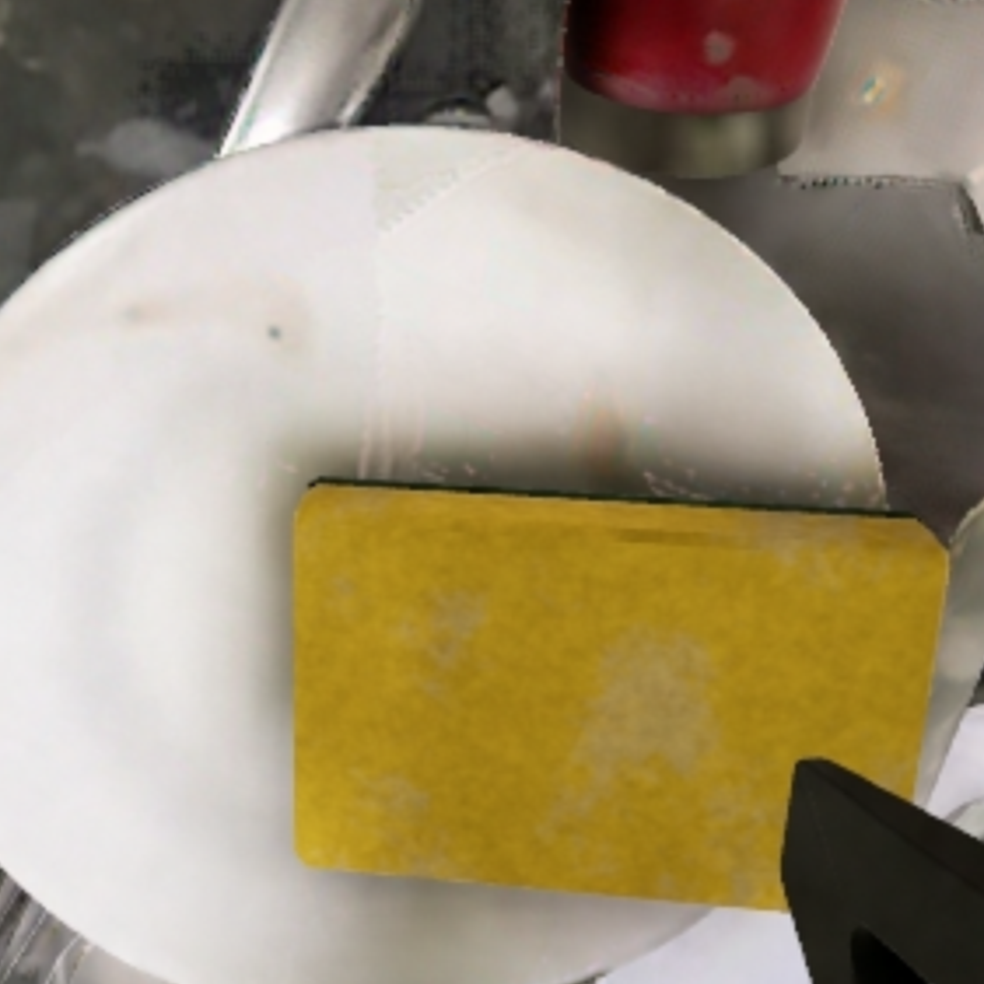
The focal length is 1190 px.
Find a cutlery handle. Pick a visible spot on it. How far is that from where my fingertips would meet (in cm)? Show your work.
Where the fingertips would meet: pixel (315, 823), depth ≈ 11.2 cm
Cutlery handle: pixel (341, 8), depth ≈ 20.0 cm
Forward = object depth - fingertip depth = 20.0 - 11.2 = 8.8 cm
Right of the fingertips ≈ 0.1 cm
Down from the fingertips ≈ -10.2 cm
Distance = √(forward² + right² + down²) = √(8.8² + 0.1² + (-10.2)²) = 13.5 cm
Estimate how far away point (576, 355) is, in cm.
21.4
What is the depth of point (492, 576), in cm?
20.5
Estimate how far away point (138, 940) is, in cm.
23.7
